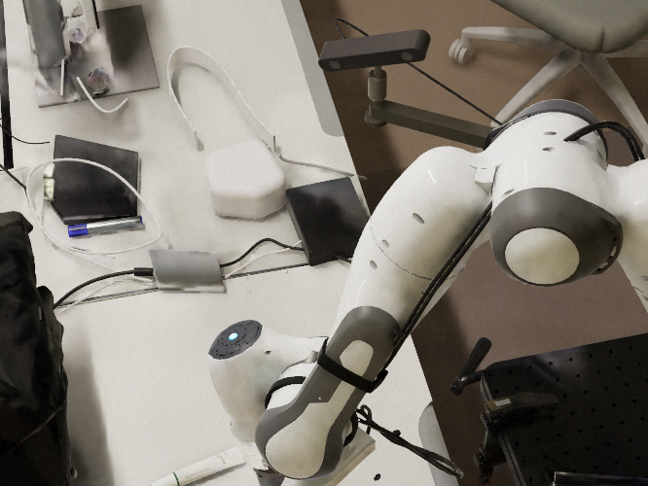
Between the monitor located at [54, 63] and the white tube located at [231, 458], what's closest to the camera?

The white tube.

From where this photo was taken, how far away is the black box located at [321, 225]?

2.20 meters.

what depth is the hub located at [172, 276] at

2.15 meters.

the depth at the white rounded block located at [244, 173]?

2.25 meters.

Give me the depth of the point at [284, 288].

2.16 meters.

Guess how far the point at [46, 162] is from the lens.

2.31 meters.

